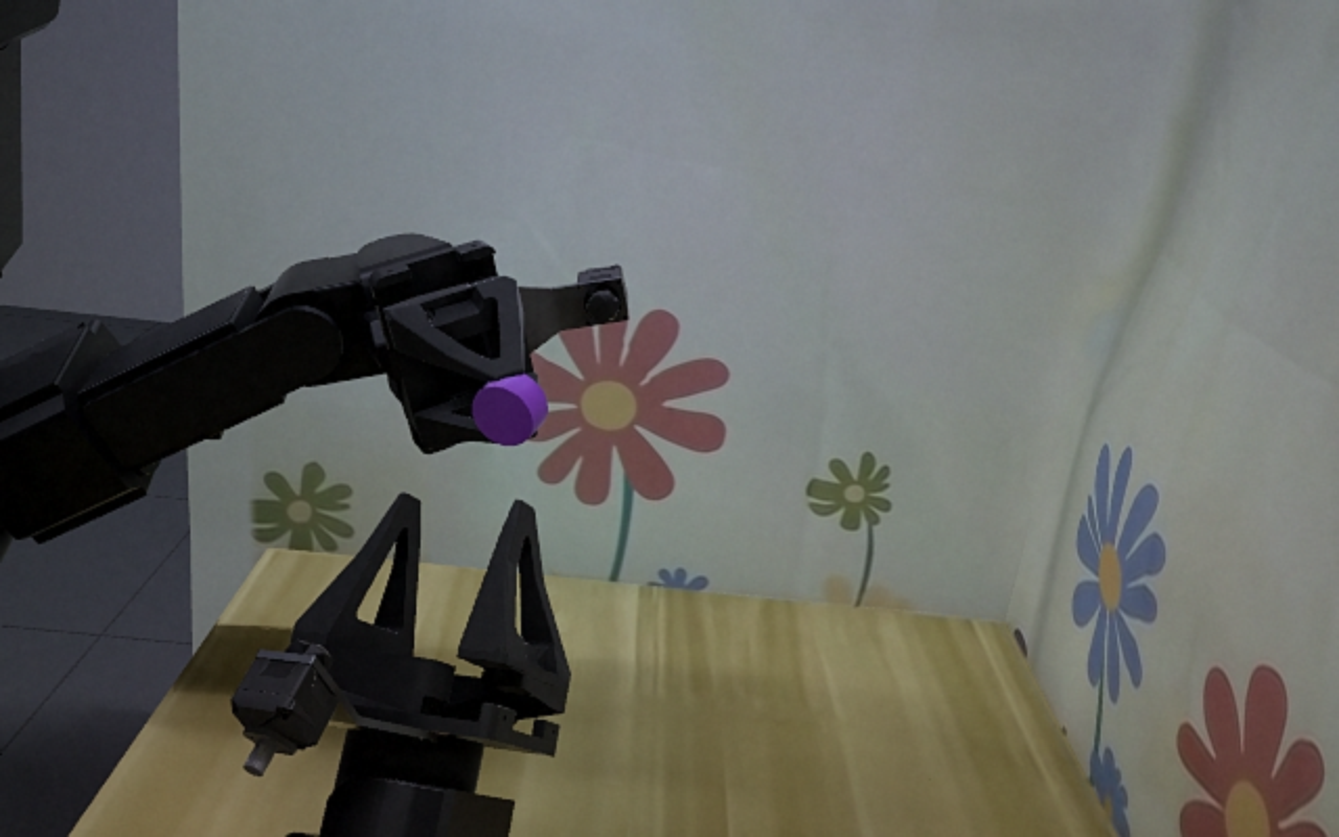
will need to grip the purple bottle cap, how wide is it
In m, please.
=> 0.035
